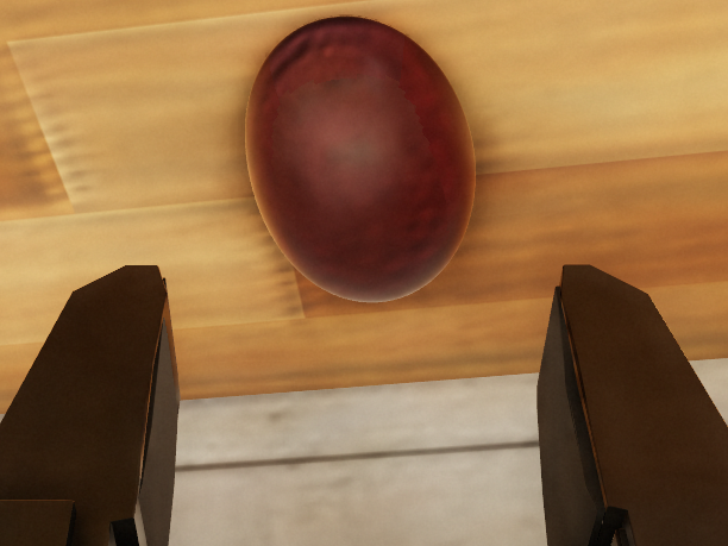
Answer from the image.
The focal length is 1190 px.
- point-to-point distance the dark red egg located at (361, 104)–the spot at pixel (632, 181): 4.7 centimetres
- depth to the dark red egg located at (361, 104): 15.1 centimetres
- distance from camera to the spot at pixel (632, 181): 17.5 centimetres
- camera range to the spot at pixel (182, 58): 15.9 centimetres
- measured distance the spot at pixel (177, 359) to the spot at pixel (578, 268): 8.4 centimetres
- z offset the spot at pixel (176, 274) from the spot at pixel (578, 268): 4.4 centimetres
